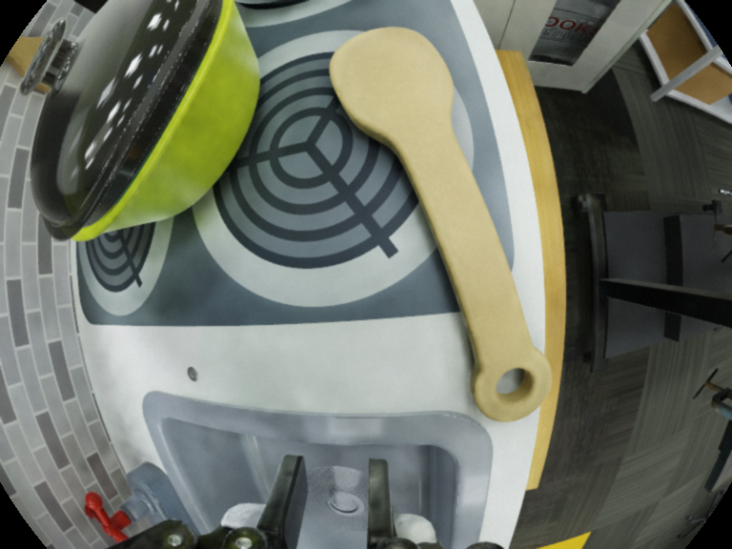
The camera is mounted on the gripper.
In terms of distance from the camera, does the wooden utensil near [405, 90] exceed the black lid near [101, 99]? Yes.
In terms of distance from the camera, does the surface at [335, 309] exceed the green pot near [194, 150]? Yes.
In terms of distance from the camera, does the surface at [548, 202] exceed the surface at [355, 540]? Yes.
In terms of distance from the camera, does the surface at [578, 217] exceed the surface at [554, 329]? Yes.
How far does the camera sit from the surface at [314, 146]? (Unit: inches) 3.9 in.
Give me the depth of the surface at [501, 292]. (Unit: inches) 3.1 in.
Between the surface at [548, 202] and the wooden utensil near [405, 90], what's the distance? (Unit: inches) 23.8 in.
